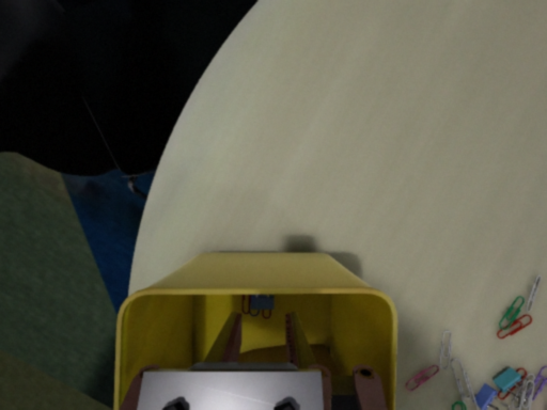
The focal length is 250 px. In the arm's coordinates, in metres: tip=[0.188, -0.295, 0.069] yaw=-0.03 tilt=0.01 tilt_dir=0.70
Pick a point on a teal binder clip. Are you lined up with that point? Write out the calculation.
Teal binder clip: pixel (506, 377)
Spot straight below the gripper: (265, 300)
Gap right in the image ~ 0.204 m
Gap up in the image ~ -0.066 m
Image right, in the arm's axes = (cos(yaw), sin(yaw)) = (cos(-0.03), sin(-0.03)) = (1.000, -0.030)
Image up, in the arm's axes = (-sin(yaw), cos(yaw)) = (0.030, 1.000)
Move = gap right * image right + gap up * image up = 0.204 * (1.000, -0.030) + (-0.066) * (0.030, 1.000) = (0.202, -0.072) m
Target = tip + move = (0.188, -0.295) + (0.202, -0.072) = (0.390, -0.367) m
Distance to move = sqrt(0.202**2 + (-0.072)**2) = 0.214 m
Lined up (within 0.02 m)? 0.214 >= 0.02, so no
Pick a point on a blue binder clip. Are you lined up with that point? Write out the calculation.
Blue binder clip: pixel (481, 401)
Spot straight below the gripper: (265, 300)
Gap right in the image ~ 0.184 m
Gap up in the image ~ -0.088 m
Image right, in the arm's axes = (cos(yaw), sin(yaw)) = (cos(-0.03), sin(-0.03)) = (1.000, -0.030)
Image up, in the arm's axes = (-sin(yaw), cos(yaw)) = (0.030, 1.000)
Move = gap right * image right + gap up * image up = 0.184 * (1.000, -0.030) + (-0.088) * (0.030, 1.000) = (0.181, -0.094) m
Target = tip + move = (0.188, -0.295) + (0.181, -0.094) = (0.369, -0.389) m
Distance to move = sqrt(0.181**2 + (-0.094)**2) = 0.204 m
Lined up (within 0.02 m)? 0.204 >= 0.02, so no
